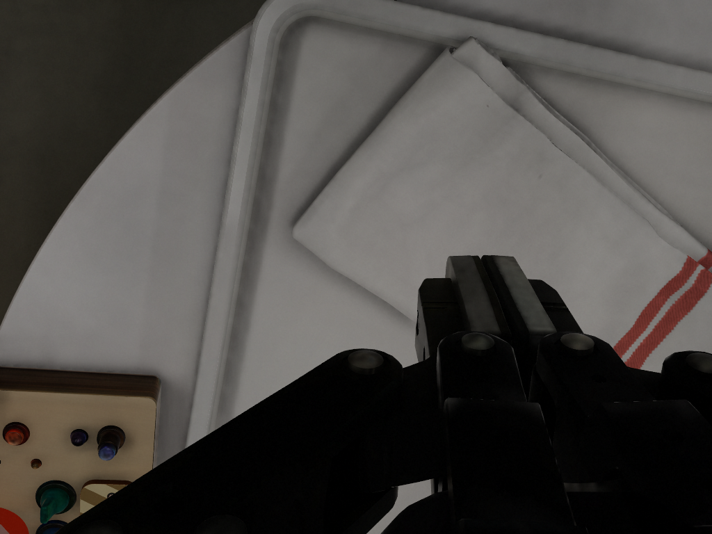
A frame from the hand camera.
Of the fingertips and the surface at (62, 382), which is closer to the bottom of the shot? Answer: The surface at (62, 382) is closer to the bottom edge than the fingertips.
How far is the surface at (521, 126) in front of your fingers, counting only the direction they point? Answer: Something like 27.0 cm.
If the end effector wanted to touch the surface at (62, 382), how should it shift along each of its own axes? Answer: 18.9 cm left, 16.8 cm down and 23.9 cm forward, relative to the hand.
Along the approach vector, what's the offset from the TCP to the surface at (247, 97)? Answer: That'd be 24.7 cm.
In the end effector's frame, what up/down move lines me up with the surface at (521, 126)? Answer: The TCP, moving up or down in the gripper frame to center on the surface at (521, 126), needs to go 2.7 cm down.
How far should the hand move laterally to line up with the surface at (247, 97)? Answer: Just about 7.4 cm left.
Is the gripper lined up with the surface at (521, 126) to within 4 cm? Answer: No
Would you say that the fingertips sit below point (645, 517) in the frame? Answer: No.
